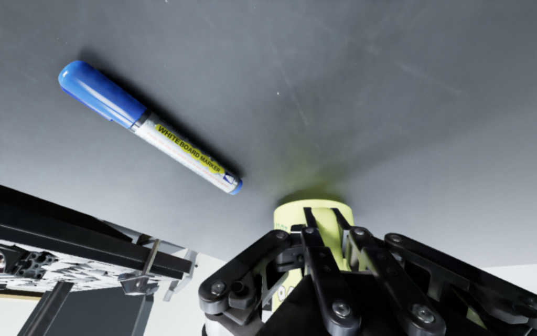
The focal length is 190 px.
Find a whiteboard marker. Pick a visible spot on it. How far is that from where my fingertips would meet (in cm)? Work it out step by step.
Where the fingertips would meet: pixel (319, 218), depth ≈ 16.5 cm
Whiteboard marker: pixel (149, 125), depth ≈ 11.8 cm
Ahead = object depth − fingertip depth = 11.8 − 16.5 = -4.7 cm
Right of the fingertips ≈ -11.6 cm
Down from the fingertips ≈ -6.9 cm
Total distance = √(ahead² + right² + down²) = √((-4.7)² + (-11.6)² + (-6.9)²) = 14.3 cm
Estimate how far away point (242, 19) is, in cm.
8.8
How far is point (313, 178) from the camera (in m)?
0.180
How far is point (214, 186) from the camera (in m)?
0.196
